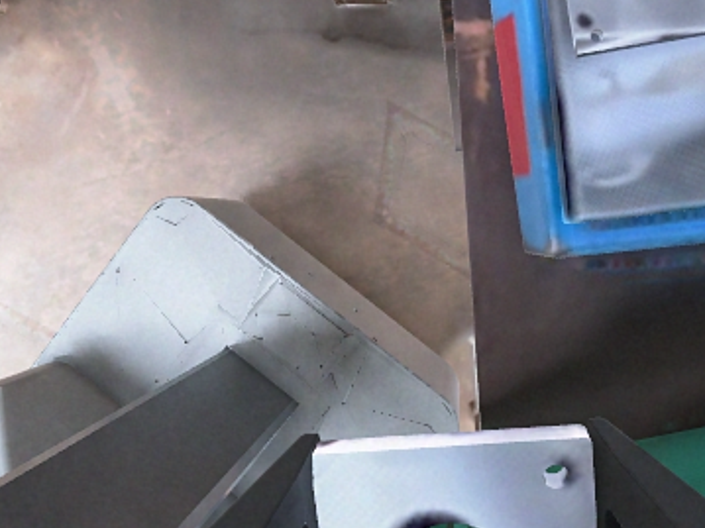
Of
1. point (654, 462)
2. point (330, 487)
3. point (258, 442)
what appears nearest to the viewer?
point (654, 462)

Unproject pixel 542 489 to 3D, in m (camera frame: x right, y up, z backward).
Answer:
(0.031, -0.037, -0.100)

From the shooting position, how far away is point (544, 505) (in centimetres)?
10.0

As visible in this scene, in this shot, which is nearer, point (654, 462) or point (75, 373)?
point (654, 462)

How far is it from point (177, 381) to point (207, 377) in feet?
0.16

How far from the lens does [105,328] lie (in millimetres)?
862

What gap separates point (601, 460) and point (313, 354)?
2.398 ft

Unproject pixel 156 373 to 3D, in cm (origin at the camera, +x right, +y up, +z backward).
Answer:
(-25.1, -14.2, -85.4)

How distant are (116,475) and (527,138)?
0.42 metres

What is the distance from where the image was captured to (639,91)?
0.20 metres

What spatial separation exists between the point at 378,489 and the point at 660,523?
1.83 inches

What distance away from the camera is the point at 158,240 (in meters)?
0.84

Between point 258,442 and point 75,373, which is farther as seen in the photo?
point 75,373

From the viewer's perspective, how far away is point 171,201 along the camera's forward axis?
0.83 m

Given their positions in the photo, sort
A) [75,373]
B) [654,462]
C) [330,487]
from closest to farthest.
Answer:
[654,462] → [330,487] → [75,373]

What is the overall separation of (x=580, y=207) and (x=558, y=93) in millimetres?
40

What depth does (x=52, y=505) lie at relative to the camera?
0.45 meters

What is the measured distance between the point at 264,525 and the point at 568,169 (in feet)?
0.54

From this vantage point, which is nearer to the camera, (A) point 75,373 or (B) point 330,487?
(B) point 330,487

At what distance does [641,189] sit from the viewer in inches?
7.94

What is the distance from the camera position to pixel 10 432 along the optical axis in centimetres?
73.2

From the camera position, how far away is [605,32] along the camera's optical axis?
0.638ft

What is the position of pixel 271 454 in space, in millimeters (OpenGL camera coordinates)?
(-100, -246, -839)
